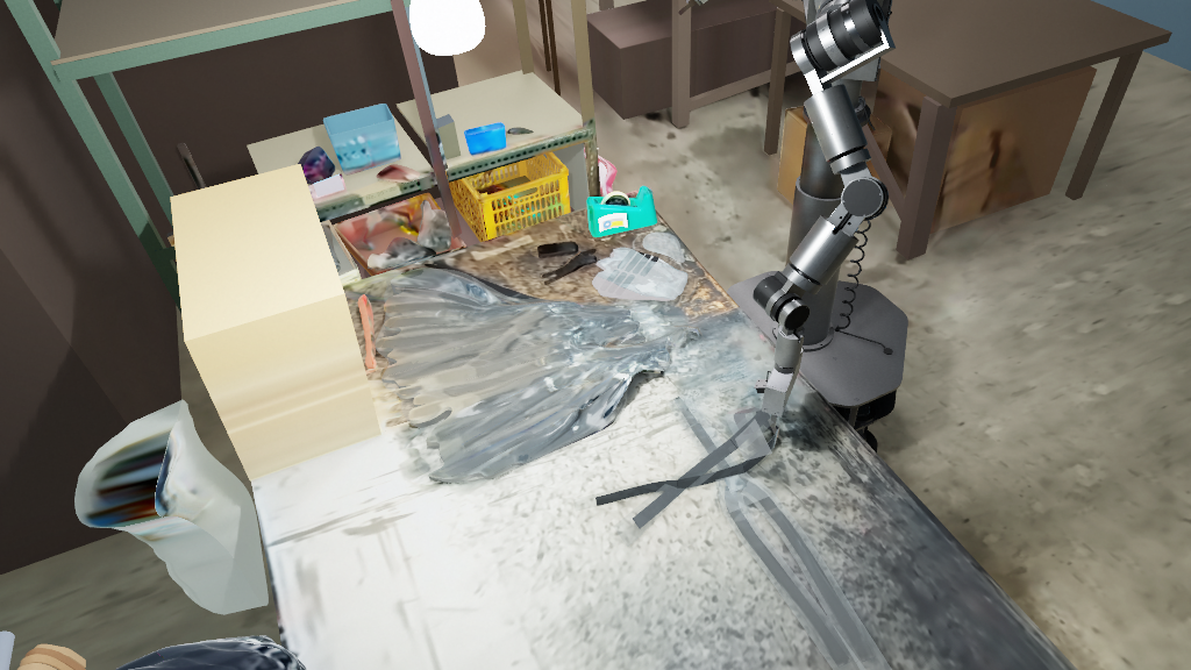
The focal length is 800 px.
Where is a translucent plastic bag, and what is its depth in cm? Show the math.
Position in the image: (620, 275)
Edge pixels: (603, 270), (687, 281)
Span in pixels = sqrt((687 - 603)**2 + (281 - 270)**2) = 85 px
True span ~ 22.9 cm
Distance = focal length * true span / span in pixels = 800 * 22.9 / 85 = 215.5 cm
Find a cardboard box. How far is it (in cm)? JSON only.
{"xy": [305, 349], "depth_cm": 158.9}
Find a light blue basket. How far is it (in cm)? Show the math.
Position in the image: (371, 137)
Edge pixels: (333, 147), (395, 129)
Span in pixels = sqrt((395 - 333)**2 + (147 - 129)**2) = 65 px
True span ~ 17.0 cm
Distance = focal length * true span / span in pixels = 800 * 17.0 / 65 = 209.2 cm
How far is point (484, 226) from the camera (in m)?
2.413
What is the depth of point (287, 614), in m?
1.513
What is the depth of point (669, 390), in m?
1.888
